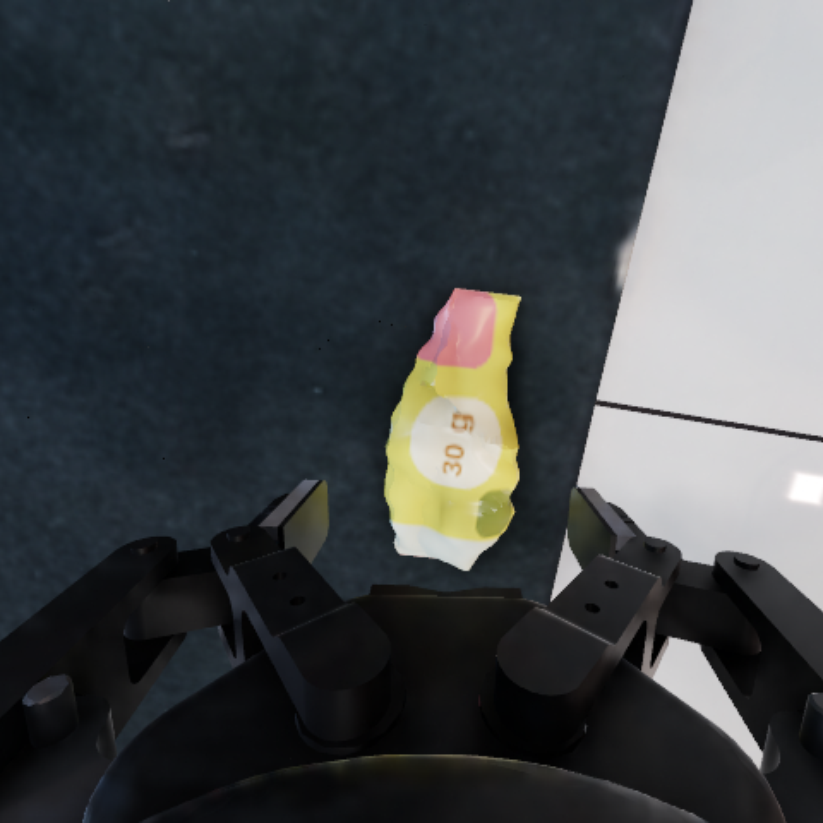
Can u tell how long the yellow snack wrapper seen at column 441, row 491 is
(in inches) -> 5.2 inches.
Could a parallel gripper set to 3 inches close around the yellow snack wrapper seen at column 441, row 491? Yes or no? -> Yes.
